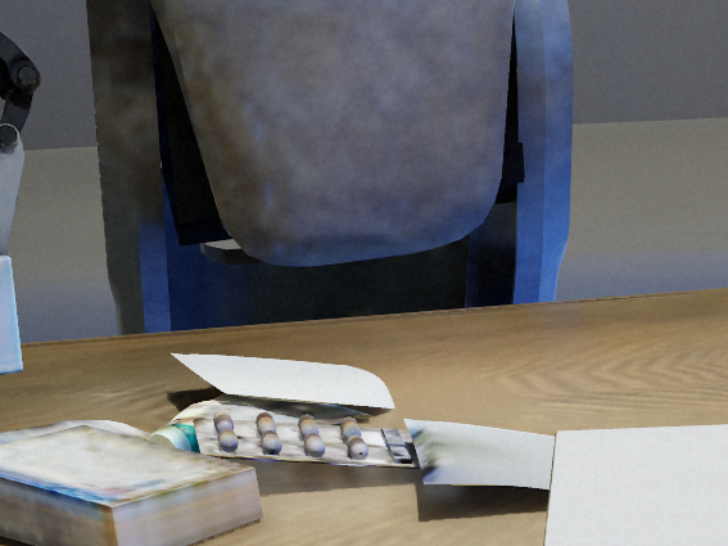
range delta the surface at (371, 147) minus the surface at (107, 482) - 0.34 metres.
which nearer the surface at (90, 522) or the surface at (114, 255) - The surface at (90, 522).
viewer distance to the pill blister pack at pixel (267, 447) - 1.27 metres.
